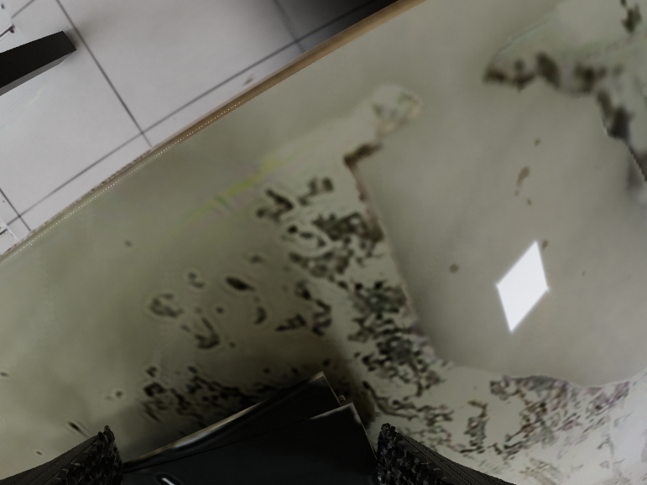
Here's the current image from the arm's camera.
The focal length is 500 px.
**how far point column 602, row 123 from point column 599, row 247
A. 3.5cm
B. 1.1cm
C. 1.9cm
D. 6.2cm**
A

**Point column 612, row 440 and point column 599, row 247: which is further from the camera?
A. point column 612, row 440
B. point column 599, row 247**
A

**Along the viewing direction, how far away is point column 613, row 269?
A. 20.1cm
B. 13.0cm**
B

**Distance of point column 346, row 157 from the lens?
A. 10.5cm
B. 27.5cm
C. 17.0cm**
A

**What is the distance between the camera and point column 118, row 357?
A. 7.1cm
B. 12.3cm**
B

